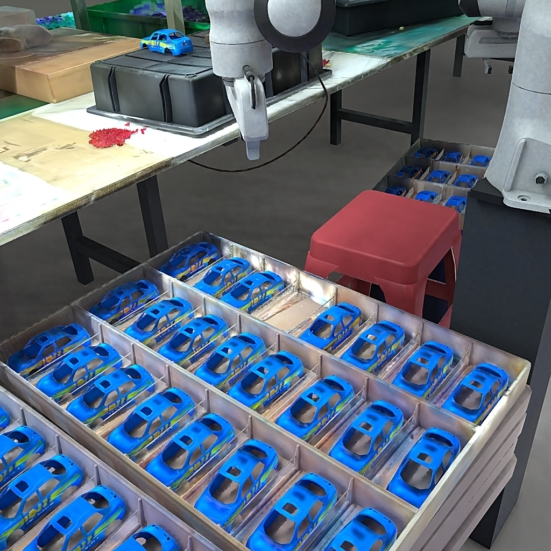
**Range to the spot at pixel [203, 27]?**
1499 millimeters

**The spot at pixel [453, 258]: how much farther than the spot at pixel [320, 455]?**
687 millimeters

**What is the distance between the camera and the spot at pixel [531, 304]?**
890 millimeters

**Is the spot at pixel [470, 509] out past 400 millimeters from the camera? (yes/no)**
yes

